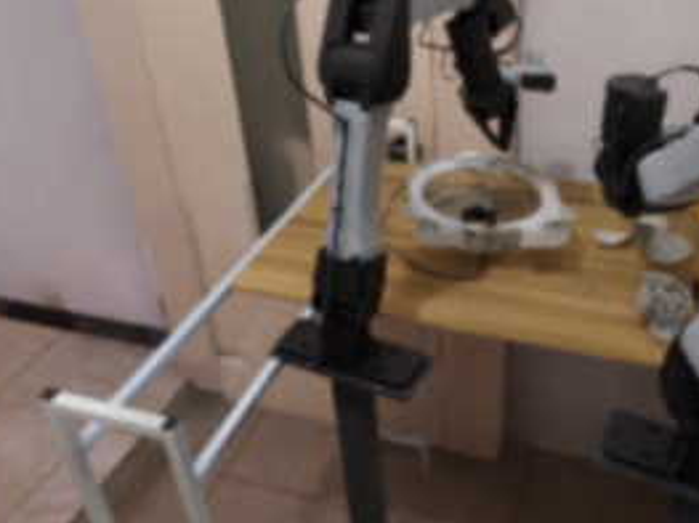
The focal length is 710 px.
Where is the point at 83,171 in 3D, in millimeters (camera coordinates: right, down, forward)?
(-748, -261, 2050)

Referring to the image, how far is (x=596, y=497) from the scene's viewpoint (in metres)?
1.819

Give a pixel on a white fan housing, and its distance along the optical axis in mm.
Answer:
(532, 234), 1024 mm

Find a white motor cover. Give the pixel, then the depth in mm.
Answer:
(663, 288), 974 mm

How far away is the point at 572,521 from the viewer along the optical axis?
1.770 meters

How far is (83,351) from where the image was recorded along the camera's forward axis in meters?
2.386

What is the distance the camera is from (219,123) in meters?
1.677

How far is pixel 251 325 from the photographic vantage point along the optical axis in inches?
79.51

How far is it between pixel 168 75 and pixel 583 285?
1.085 meters

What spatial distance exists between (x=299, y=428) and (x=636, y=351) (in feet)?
4.462

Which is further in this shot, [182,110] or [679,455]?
[182,110]

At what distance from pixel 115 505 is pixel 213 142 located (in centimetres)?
101.0

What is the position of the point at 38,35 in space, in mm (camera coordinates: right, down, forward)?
(-792, -582, 1842)

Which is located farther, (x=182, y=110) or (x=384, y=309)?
(x=182, y=110)

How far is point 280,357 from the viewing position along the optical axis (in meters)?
0.976

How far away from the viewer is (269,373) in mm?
961

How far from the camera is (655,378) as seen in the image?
1699 millimetres

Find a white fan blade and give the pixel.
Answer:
[668,242]

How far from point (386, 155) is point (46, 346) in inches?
58.37
